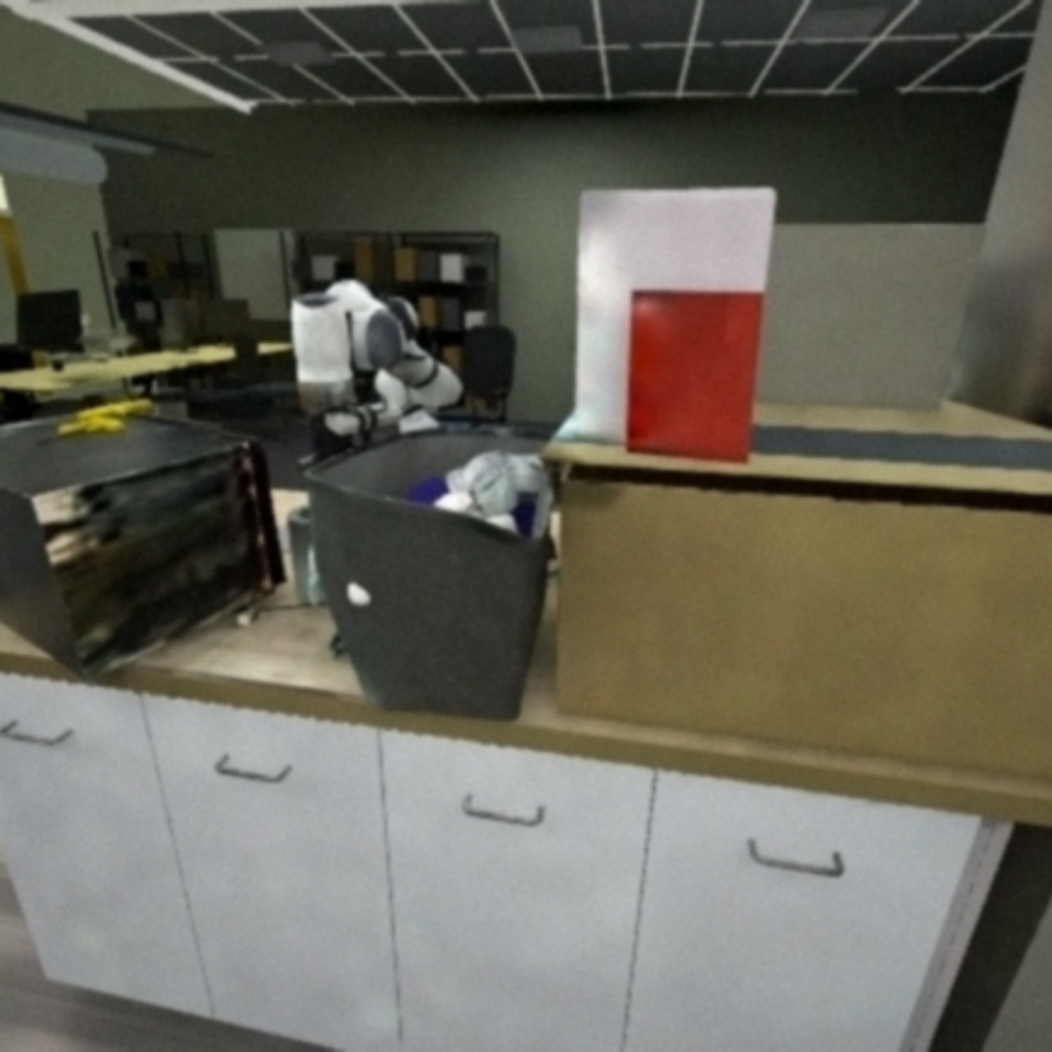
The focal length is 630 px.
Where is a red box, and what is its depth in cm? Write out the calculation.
Location: (668, 415)
Opposite edges: (691, 457), (697, 292)
Size in the image = sqrt((697 - 691)**2 + (457 - 292)**2) = 165 px
Actual size ~ 16.7 cm
Distance = focal length * actual size / size in the image = 630 * 16.7 / 165 = 63.8 cm
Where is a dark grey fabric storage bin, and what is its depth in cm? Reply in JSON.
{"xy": [422, 580], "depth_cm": 70.9}
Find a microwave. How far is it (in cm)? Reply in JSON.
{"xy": [69, 515], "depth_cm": 78.9}
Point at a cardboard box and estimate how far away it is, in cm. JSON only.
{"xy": [894, 566], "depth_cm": 66.3}
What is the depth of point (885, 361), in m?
1.065
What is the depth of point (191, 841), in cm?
102.5
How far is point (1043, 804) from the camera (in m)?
0.701
